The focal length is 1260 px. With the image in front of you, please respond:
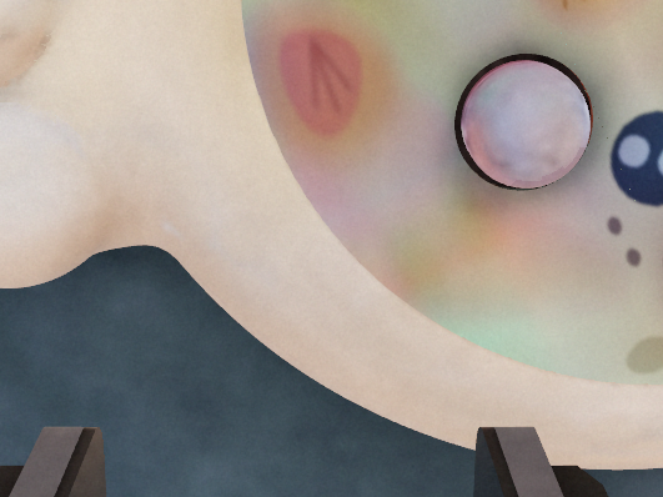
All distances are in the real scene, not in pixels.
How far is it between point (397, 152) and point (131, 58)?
0.05 m

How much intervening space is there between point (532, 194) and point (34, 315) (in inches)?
4.57

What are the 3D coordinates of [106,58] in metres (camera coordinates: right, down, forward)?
(-0.039, -0.033, 0.215)

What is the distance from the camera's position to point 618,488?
0.933 ft

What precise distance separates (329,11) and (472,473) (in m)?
0.12

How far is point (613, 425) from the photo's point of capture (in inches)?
9.00

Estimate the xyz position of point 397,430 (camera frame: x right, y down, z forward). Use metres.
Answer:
(0.015, 0.040, 0.280)

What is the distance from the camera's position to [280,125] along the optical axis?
212mm

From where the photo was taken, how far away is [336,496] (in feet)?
0.93

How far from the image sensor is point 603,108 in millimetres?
212

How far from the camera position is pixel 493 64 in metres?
0.21

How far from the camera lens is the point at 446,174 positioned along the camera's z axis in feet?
0.70

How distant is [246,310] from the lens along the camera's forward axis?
0.23m

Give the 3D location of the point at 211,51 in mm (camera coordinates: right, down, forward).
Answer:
(-20, -33, 209)

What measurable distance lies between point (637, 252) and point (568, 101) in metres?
0.03

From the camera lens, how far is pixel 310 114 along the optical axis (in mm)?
212
